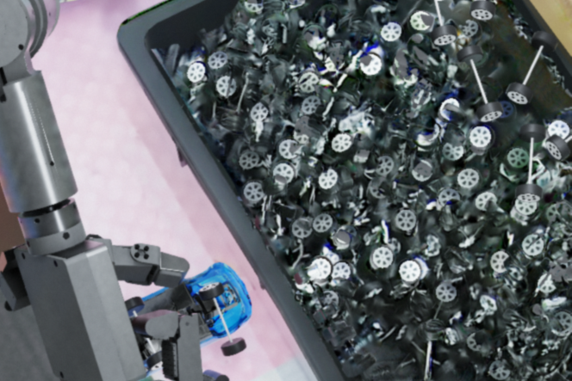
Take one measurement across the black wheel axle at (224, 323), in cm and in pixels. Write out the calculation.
Actual span ≈ 5.8 cm
Opposite edges: (208, 284), (236, 353)
Span in the image = √((236 − 208)² + (353 − 284)²) = 74 px
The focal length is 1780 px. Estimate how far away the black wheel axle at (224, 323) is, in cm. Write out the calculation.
Depth = focal length × actual span ÷ span in the image = 1780 × 5.8 ÷ 74 = 139.5 cm
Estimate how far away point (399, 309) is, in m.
1.390
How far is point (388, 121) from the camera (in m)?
1.367
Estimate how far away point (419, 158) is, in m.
1.359
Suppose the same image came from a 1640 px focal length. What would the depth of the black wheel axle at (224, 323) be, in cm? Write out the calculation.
Depth = focal length × actual span ÷ span in the image = 1640 × 5.8 ÷ 74 = 128.5 cm
